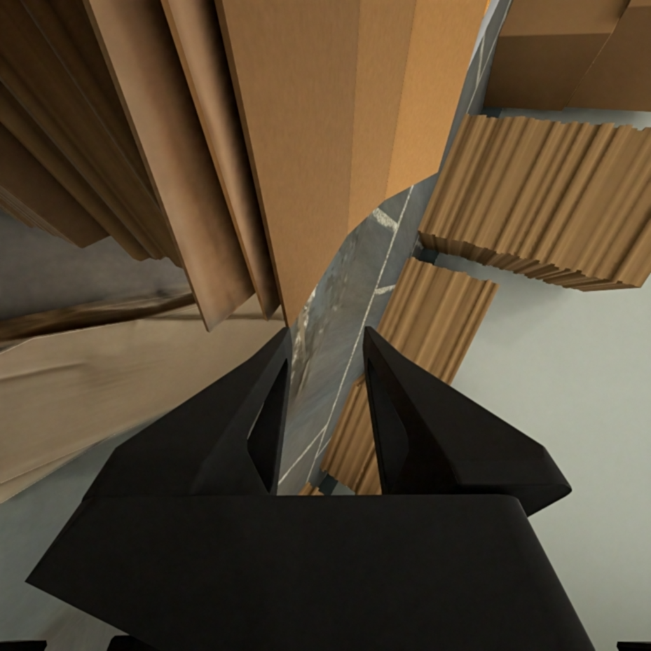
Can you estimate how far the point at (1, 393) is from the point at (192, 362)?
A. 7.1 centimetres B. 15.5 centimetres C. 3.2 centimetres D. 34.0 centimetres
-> B.
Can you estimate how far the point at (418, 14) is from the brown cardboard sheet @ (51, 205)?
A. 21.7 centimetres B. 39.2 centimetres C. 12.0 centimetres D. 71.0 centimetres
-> A.
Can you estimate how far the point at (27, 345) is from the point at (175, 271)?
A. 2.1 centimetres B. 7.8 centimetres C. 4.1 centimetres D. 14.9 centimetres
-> D.
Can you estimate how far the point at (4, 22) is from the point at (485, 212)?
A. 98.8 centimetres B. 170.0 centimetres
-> B.
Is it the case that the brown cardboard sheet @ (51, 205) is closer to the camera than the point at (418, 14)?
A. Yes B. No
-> A.
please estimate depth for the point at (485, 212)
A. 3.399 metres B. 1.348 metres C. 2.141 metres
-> B.
